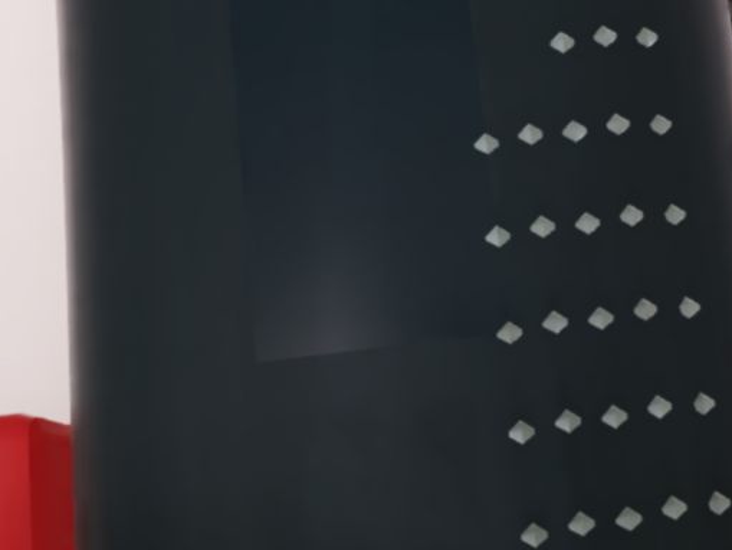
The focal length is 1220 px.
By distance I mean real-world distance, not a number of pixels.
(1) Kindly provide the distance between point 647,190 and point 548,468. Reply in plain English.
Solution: The actual distance between point 647,190 and point 548,468 is close to 0.027 m.
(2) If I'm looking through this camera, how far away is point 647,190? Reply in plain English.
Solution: From where the picture was taken, point 647,190 is about 0.108 m away.
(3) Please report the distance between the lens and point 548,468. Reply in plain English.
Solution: From the viewpoint of this photo, point 548,468 is 0.102 m away.
